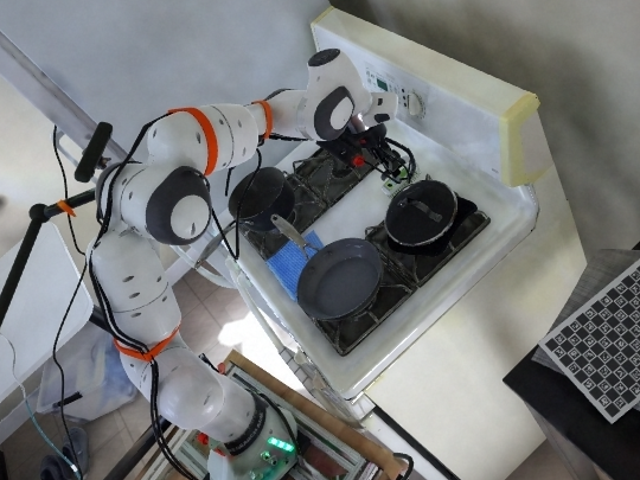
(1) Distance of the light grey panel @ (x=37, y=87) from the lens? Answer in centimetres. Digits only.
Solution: 145
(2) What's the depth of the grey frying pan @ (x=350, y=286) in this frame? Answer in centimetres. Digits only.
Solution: 136
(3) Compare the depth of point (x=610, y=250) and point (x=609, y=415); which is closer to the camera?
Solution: point (x=609, y=415)
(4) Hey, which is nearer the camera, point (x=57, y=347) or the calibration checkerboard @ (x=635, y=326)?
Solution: calibration checkerboard @ (x=635, y=326)
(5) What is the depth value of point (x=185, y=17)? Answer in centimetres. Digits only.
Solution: 152
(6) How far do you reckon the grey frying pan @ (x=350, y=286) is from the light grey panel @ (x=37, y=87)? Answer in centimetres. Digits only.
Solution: 84
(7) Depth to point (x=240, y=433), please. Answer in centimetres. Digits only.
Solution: 121
